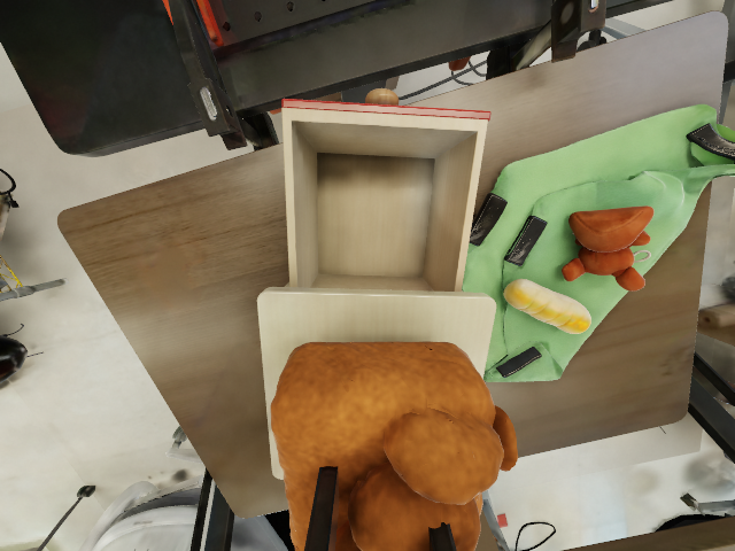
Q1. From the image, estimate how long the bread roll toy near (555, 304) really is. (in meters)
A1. 0.095 m end to end.

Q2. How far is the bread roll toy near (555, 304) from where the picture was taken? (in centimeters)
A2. Somewhere near 24.0 cm.

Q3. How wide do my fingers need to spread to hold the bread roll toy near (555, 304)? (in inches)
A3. It's about 1.3 in across.

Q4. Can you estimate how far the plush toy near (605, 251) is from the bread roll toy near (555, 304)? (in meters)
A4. About 0.061 m apart.

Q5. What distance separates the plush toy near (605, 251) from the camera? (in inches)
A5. Its depth is about 8.7 in.

